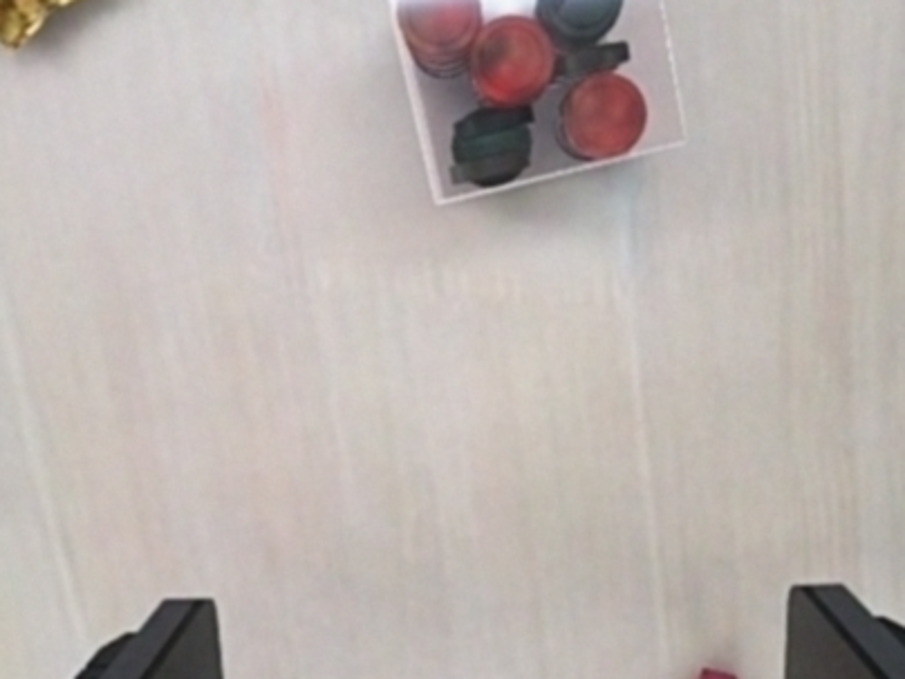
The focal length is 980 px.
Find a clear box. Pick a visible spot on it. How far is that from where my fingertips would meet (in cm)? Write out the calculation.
Where the fingertips would meet: pixel (500, 633), depth: about 15.4 cm
Clear box: pixel (525, 97), depth: about 31.2 cm
Ahead = object depth - fingertip depth = 31.2 - 15.4 = 15.8 cm
Right of the fingertips: about 1.5 cm
Down from the fingertips: about -13.6 cm
Total distance = sqrt(ahead^2 + right^2 + down^2) = sqrt(15.8^2 + 1.5^2 + (-13.6)^2) = 20.9 cm
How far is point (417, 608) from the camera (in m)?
0.477
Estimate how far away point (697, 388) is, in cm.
45.1
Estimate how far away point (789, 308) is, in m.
0.442
